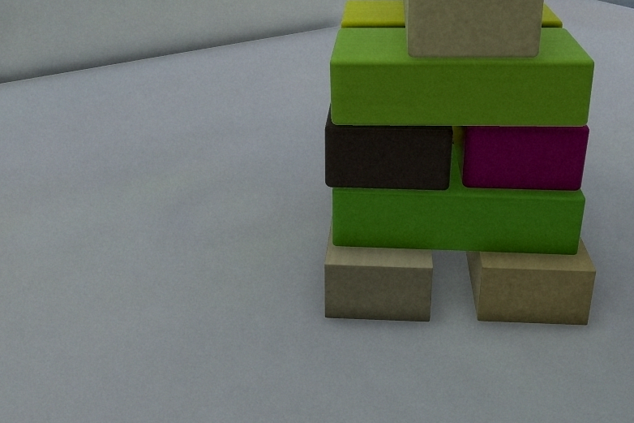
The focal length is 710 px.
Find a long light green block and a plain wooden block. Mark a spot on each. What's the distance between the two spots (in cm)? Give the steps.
Long light green block: pixel (421, 97), depth ≈ 14.9 cm
Plain wooden block: pixel (491, 19), depth ≈ 14.3 cm
Offset in the image plane ≈ 2.1 cm
Depth offset = 14.9 - 14.3 = 0.6 cm
Total distance = √(offset in the image plane² + depth offset²) = √(2.1² + 0.6²) = 2.2 cm
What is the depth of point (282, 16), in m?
0.384
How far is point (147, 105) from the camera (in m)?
0.286
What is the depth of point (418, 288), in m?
0.159
